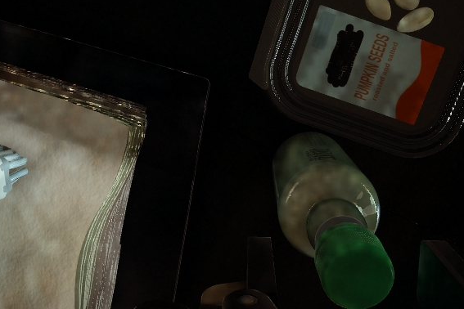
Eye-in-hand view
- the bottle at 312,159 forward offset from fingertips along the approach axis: 8.6 cm
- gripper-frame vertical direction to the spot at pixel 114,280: Down
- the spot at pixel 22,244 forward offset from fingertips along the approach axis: 9.2 cm
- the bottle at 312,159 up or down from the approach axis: Up
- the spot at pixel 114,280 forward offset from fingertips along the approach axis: 13.1 cm
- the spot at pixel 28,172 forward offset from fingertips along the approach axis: 9.3 cm
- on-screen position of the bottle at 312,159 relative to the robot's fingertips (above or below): Above
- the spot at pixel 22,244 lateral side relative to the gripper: Left
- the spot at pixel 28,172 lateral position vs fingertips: Left: 14.3 cm
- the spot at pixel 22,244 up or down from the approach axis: Down
